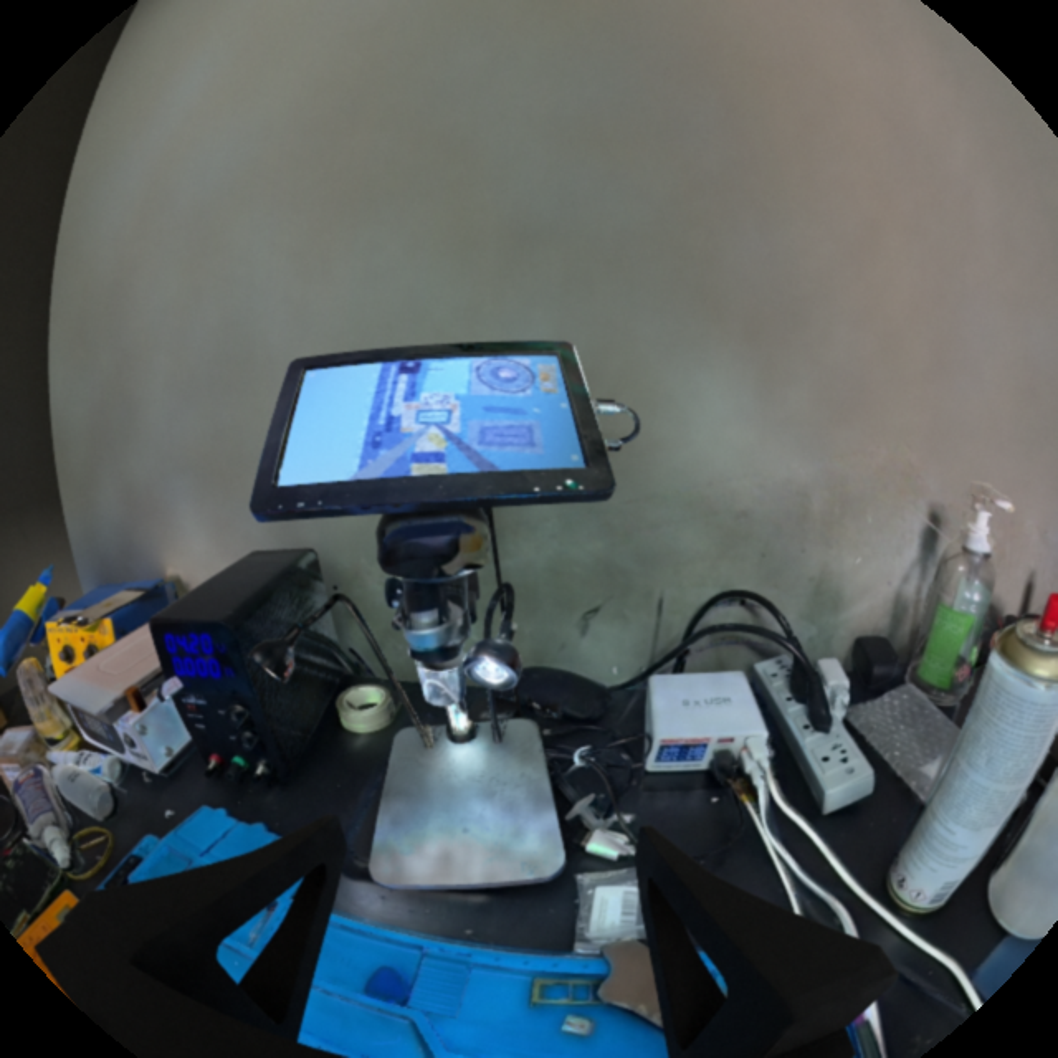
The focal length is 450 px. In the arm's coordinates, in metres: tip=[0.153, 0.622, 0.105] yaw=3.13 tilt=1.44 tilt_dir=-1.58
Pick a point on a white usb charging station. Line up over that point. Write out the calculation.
White usb charging station: at (681, 743)
Spot straight below the gripper: (525, 994)
Gap right in the picture ~ 0.111 m
Gap up in the picture ~ 0.157 m
Picture right, in the arm's axes = (cos(yaw), sin(yaw)) = (cos(3.13), sin(3.13)) = (-1.000, 0.012)
Picture up, in the arm's axes = (-sin(yaw), cos(yaw)) = (-0.012, -1.000)
Move = gap right * picture right + gap up * picture up = 0.111 * (-1.000, 0.012) + 0.157 * (-0.012, -1.000) = (-0.113, -0.156) m
Target = tip + move = (0.153, 0.622) + (-0.113, -0.156) = (0.040, 0.466) m
Length of the move = sqrt((-0.113)**2 + (-0.156)**2) = 0.193 m
Lined up before moving (within 0.02 m)? 0.193 >= 0.02, so no
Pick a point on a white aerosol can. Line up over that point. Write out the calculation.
White aerosol can: at (989, 746)
Spot straight below the gripper: (525, 994)
Gap right in the picture ~ 0.213 m
Gap up in the picture ~ 0.003 m
Picture right, in the arm's axes = (cos(yaw), sin(yaw)) = (cos(3.13), sin(3.13)) = (-1.000, 0.012)
Picture up, in the arm's axes = (-sin(yaw), cos(yaw)) = (-0.012, -1.000)
Move = gap right * picture right + gap up * picture up = 0.213 * (-1.000, 0.012) + 0.003 * (-0.012, -1.000) = (-0.213, 0.000) m
Target = tip + move = (0.153, 0.622) + (-0.213, 0.000) = (-0.060, 0.622) m
Length of the move = sqrt((-0.213)**2 + 0.000**2) = 0.213 m
Lined up before moving (within 0.02 m)? 0.213 >= 0.02, so no
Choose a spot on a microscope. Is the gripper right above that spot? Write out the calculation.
Microscope: at (438, 410)
Spot straight below the gripper: (525, 994)
Gap right in the picture ~ -0.029 m
Gap up in the picture ~ 0.163 m
Picture right, in the arm's axes = (cos(yaw), sin(yaw)) = (cos(3.13), sin(3.13)) = (-1.000, 0.012)
Picture up, in the arm's axes = (-sin(yaw), cos(yaw)) = (-0.012, -1.000)
Move = gap right * picture right + gap up * picture up = -0.029 * (-1.000, 0.012) + 0.163 * (-0.012, -1.000) = (0.027, -0.163) m
Target = tip + move = (0.153, 0.622) + (0.027, -0.163) = (0.180, 0.459) m
Length of the move = sqrt(0.027**2 + (-0.163)**2) = 0.165 m
Lined up (within 0.02 m)? 0.165 >= 0.02, so no
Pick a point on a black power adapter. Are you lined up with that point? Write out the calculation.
Black power adapter: at (873, 658)
Spot straight below the gripper: (525, 994)
Gap right in the picture ~ 0.340 m
Gap up in the picture ~ 0.220 m
Picture right, in the arm's axes = (cos(yaw), sin(yaw)) = (cos(3.13), sin(3.13)) = (-1.000, 0.012)
Picture up, in the arm's axes = (-sin(yaw), cos(yaw)) = (-0.012, -1.000)
Move = gap right * picture right + gap up * picture up = 0.340 * (-1.000, 0.012) + 0.220 * (-0.012, -1.000) = (-0.343, -0.216) m
Target = tip + move = (0.153, 0.622) + (-0.343, -0.216) = (-0.190, 0.406) m
Length of the move = sqrt((-0.343)**2 + (-0.216)**2) = 0.405 m
Lined up (within 0.02 m)? 0.405 >= 0.02, so no
